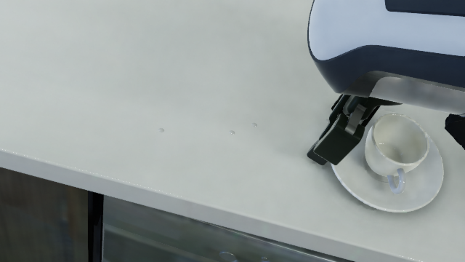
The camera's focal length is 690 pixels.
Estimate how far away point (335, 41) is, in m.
0.433
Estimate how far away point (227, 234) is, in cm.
73.4
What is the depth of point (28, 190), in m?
0.790
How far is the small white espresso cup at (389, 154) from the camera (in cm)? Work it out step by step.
Actual size ~ 6.8 cm
Endpoints: (377, 173), (413, 119)
Size in the image = sqrt((413 - 377)**2 + (173 - 119)**2) = 65 px
Depth = focal length * actual size / size in the image = 690 * 6.8 / 65 = 72.2 cm
